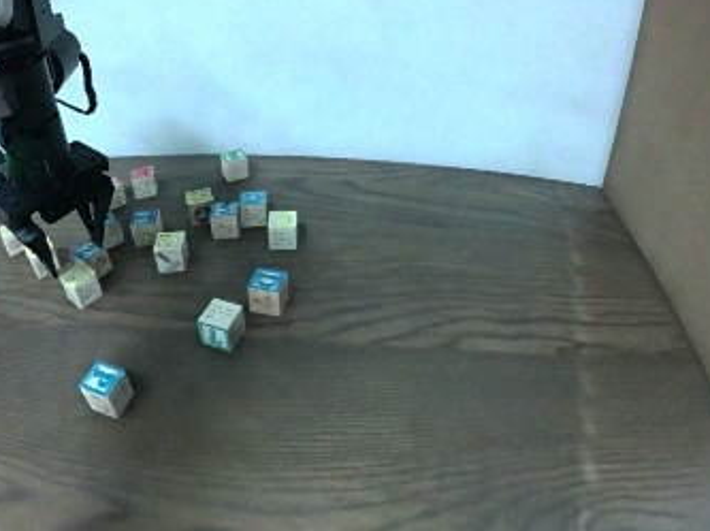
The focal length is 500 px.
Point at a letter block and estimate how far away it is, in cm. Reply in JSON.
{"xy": [271, 299], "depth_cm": 45.4}
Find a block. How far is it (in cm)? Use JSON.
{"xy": [73, 282], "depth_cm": 45.5}
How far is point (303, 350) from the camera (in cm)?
44.1
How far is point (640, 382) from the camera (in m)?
0.42
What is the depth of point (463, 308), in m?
0.48
